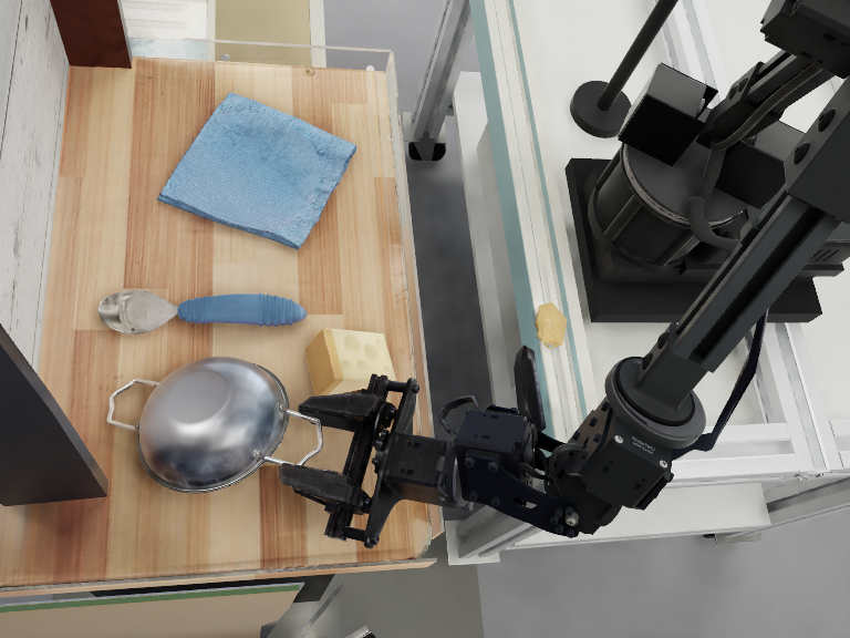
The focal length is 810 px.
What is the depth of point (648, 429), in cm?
35.5
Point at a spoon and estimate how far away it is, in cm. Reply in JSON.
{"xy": [254, 307], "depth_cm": 54.0}
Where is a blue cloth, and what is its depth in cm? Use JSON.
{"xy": [270, 171], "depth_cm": 59.8}
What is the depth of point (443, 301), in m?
1.165
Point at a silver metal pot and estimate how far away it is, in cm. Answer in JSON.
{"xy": [186, 425], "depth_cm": 46.1}
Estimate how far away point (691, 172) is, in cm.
54.2
